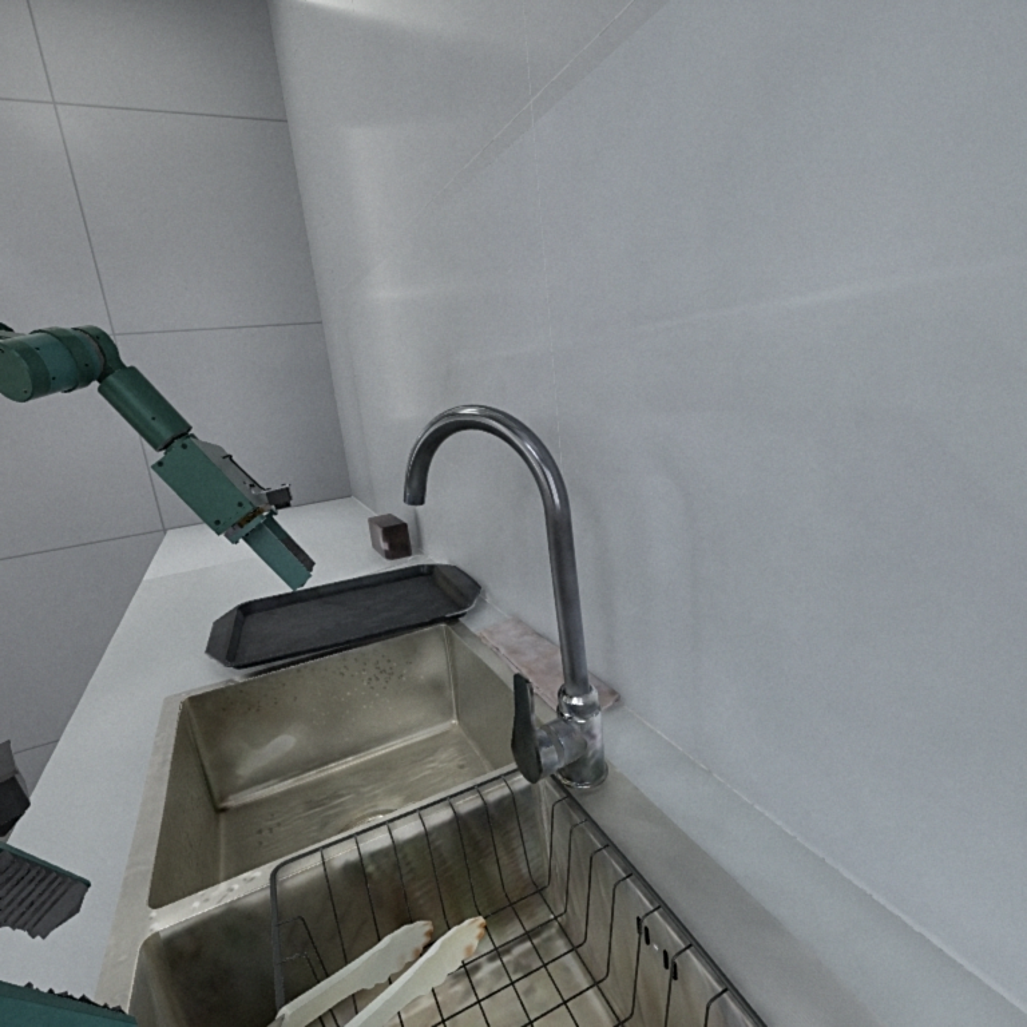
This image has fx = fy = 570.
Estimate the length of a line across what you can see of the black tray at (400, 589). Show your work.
Physical size: about 43.2 cm
Opposite edges: (207, 644), (475, 581)
Apparent size = sqrt((475 - 207)^2 + (644 - 581)^2) = 275 px
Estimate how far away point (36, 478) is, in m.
1.669
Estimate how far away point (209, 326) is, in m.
1.792
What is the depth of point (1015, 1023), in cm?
31.9
